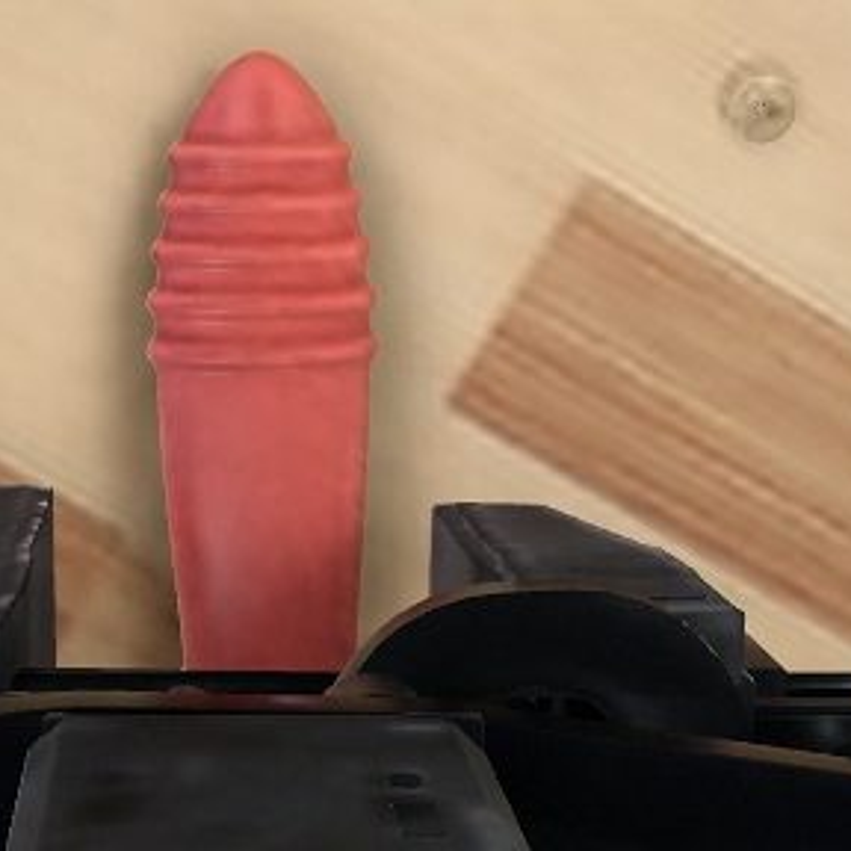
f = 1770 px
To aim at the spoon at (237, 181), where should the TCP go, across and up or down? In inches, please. right: 0.0in and up: 1.6in
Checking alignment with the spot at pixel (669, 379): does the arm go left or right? right
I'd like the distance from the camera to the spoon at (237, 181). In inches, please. 7.1in
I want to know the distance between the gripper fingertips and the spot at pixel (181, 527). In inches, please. 0.5in
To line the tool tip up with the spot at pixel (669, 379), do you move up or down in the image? up
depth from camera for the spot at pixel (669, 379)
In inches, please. 7.7in
